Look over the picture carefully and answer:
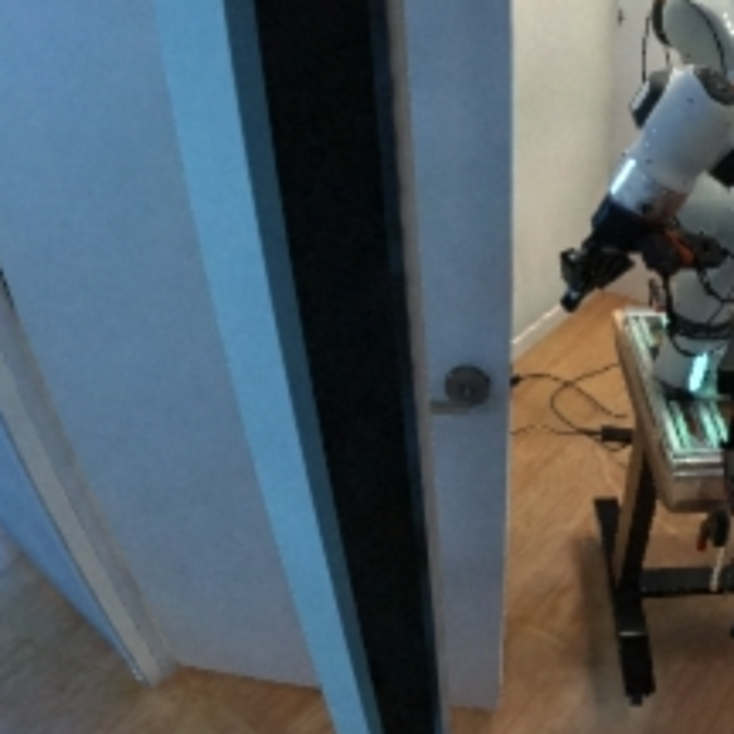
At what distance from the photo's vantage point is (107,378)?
3.948 feet

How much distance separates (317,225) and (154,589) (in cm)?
130.7

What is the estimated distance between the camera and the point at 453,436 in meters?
1.106

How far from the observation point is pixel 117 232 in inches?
40.57

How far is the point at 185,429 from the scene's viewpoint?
48.41 inches

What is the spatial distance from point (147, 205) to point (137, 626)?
3.464 feet

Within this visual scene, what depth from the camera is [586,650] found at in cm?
166.7

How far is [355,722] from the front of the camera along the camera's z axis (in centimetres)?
72.5

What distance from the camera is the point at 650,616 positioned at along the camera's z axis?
172.1cm

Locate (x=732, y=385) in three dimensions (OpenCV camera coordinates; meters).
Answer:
(0.333, 0.011, 0.620)

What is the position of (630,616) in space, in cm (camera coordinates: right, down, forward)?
(60.4, 56.9, 155.5)

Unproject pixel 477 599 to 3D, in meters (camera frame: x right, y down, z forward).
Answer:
(0.204, 0.432, 1.316)

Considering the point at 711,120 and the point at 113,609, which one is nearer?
the point at 711,120

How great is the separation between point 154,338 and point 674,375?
89.8 cm

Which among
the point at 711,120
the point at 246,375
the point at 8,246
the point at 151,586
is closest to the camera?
the point at 246,375

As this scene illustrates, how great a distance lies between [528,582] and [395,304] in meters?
1.517

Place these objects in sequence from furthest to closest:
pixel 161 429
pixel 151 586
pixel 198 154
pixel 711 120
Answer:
pixel 151 586 → pixel 161 429 → pixel 711 120 → pixel 198 154

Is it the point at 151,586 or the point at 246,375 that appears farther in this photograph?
the point at 151,586

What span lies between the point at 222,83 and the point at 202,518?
110.8cm

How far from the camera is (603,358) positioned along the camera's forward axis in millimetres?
2693

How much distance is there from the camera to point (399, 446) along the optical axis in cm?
61.5

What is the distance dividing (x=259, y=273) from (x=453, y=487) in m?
0.807
